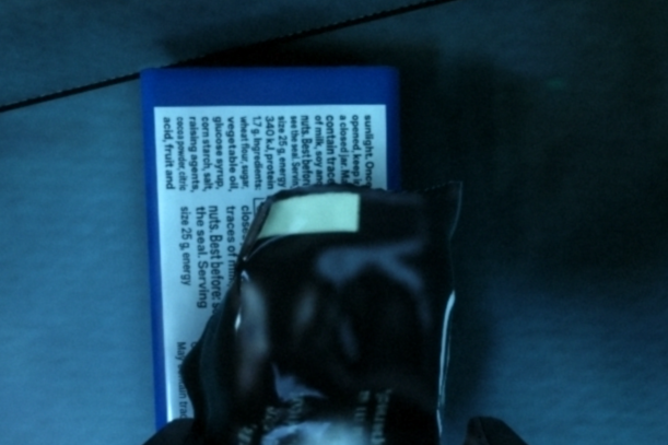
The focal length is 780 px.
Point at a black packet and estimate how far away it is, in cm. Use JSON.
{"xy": [288, 354], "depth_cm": 7.7}
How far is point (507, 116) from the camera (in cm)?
14.1
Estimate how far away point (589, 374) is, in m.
0.146
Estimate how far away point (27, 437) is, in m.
0.141
